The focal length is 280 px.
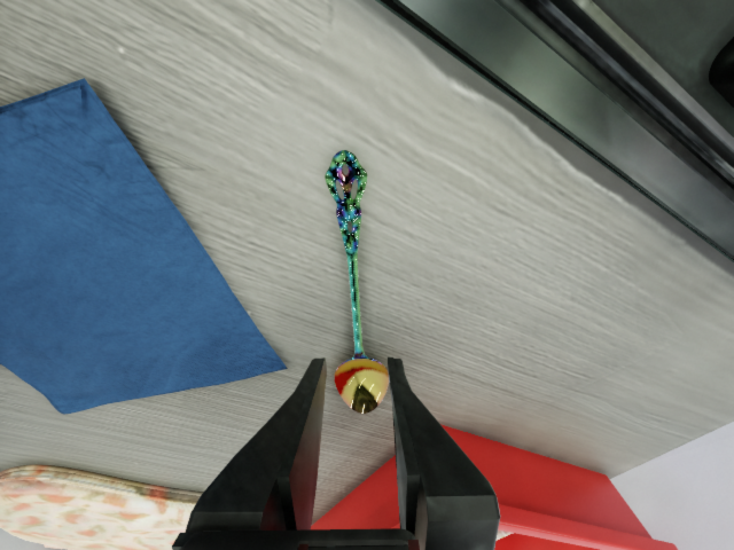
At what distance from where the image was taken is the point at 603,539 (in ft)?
0.798

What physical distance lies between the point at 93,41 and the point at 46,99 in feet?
0.105

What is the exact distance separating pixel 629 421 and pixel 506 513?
17.2cm

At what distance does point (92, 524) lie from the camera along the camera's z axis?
328 mm

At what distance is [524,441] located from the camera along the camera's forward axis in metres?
0.299

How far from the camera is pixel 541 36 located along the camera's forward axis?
13.5 centimetres

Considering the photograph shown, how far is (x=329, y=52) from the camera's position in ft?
0.394

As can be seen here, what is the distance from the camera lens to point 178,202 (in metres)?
0.153

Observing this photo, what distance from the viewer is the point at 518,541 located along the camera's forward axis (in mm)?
400

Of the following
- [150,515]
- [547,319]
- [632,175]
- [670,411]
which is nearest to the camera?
[632,175]

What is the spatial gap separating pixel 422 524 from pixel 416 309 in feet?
0.411

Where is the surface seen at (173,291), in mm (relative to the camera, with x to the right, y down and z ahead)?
(-124, 11, 183)

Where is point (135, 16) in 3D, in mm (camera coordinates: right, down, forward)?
(-92, -102, 113)

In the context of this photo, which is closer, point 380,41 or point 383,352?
point 380,41

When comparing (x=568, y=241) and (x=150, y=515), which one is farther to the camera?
(x=150, y=515)

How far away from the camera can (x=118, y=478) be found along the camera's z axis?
32.0 cm

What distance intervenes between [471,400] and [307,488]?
0.621ft

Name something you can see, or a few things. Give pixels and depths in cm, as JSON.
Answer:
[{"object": "blue napkin", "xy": [85, 293], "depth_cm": 18.2}, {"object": "iridescent spoon", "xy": [360, 383], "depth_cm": 23.6}]
